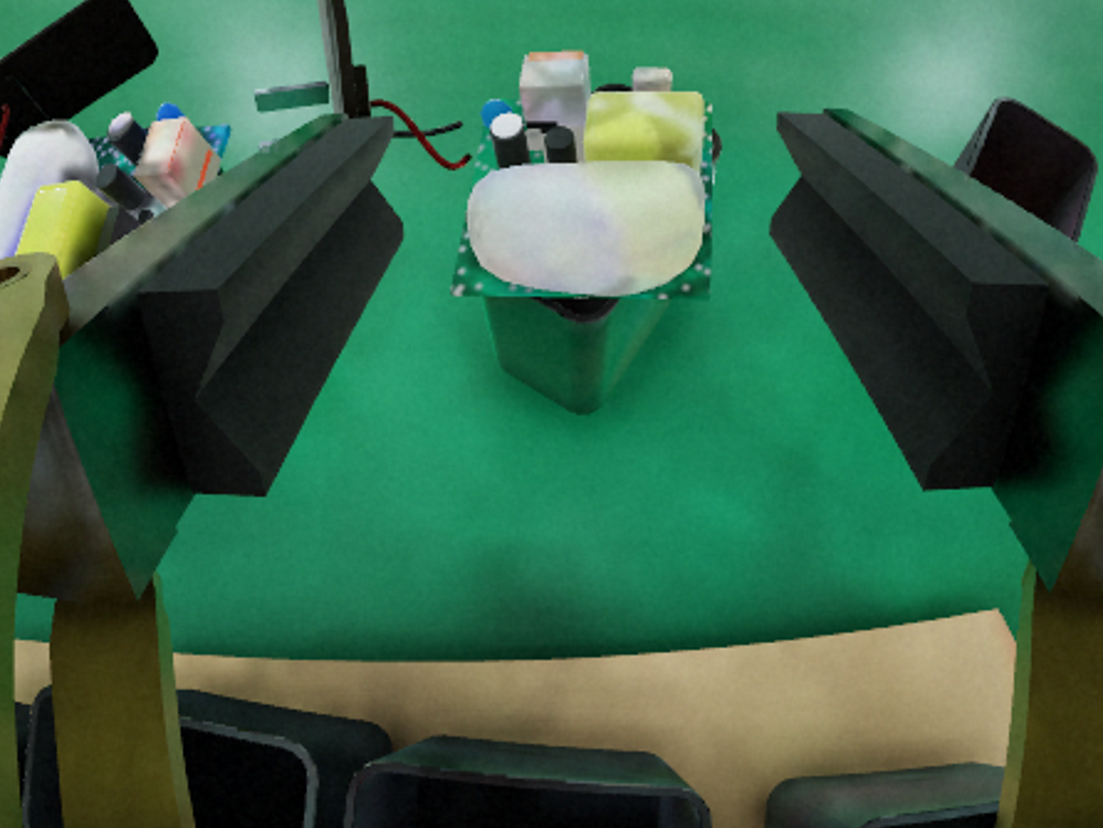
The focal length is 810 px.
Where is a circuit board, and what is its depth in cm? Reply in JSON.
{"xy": [560, 213], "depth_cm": 12.7}
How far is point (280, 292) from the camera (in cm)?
8.4
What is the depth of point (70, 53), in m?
0.159
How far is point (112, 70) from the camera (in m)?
0.171
